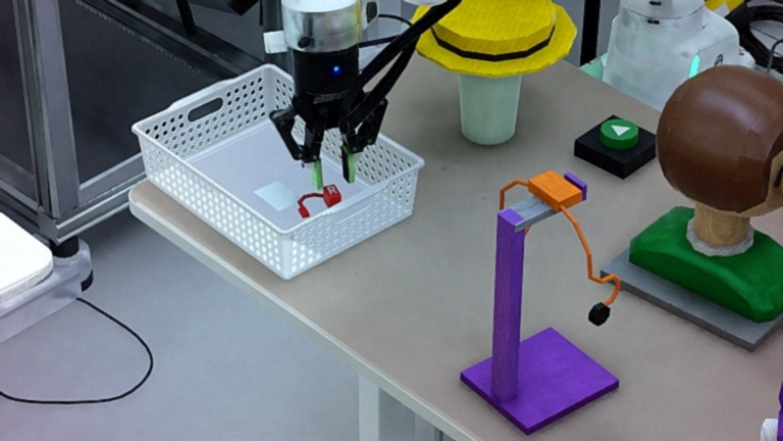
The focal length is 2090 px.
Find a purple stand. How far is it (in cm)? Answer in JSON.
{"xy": [526, 389], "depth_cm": 217.4}
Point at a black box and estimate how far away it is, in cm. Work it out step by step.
Location: (621, 137)
Edge pixels: (587, 131), (649, 161)
Apparent span = √((649 - 587)² + (161 - 131)²) = 69 px
True span ≈ 8.3 cm
Depth = focal length · true span / apparent span = 2090 · 8.3 / 69 = 251.4 cm
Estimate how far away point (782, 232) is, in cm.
241.5
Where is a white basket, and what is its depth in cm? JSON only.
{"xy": [252, 189], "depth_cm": 247.9}
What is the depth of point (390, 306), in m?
2.304
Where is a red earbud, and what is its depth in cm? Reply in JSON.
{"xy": [332, 195], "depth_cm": 243.1}
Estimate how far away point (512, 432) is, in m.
2.139
